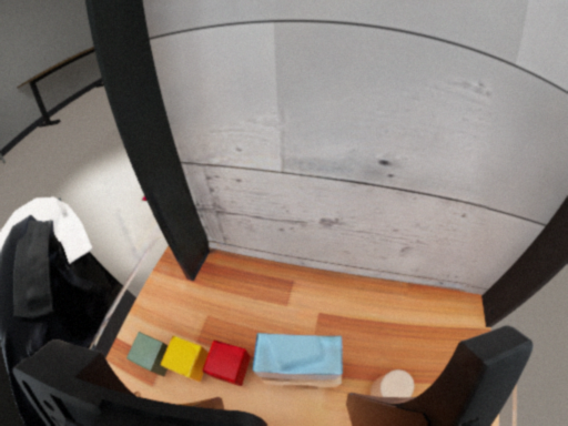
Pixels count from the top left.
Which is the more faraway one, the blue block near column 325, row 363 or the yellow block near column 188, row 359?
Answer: Between the blue block near column 325, row 363 and the yellow block near column 188, row 359, the more distant from the lens is the yellow block.
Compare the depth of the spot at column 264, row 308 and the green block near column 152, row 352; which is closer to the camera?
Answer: Between the spot at column 264, row 308 and the green block near column 152, row 352, the one that comes first in depth is the green block near column 152, row 352.
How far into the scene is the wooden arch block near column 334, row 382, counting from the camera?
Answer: Looking through the camera, the wooden arch block near column 334, row 382 is about 165 millimetres away.
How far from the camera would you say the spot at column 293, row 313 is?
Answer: The photo places the spot at column 293, row 313 at a depth of 238 millimetres.
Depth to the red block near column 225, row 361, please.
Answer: The photo places the red block near column 225, row 361 at a depth of 179 millimetres.
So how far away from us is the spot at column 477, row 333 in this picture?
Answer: The camera sees the spot at column 477, row 333 at a depth of 200 millimetres.
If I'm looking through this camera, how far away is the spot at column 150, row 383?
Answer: The spot at column 150, row 383 lies at roughly 184 millimetres from the camera.
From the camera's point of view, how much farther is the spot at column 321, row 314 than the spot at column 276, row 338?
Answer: The front-to-back separation from the spot at column 276, row 338 back to the spot at column 321, row 314 is 70 millimetres.
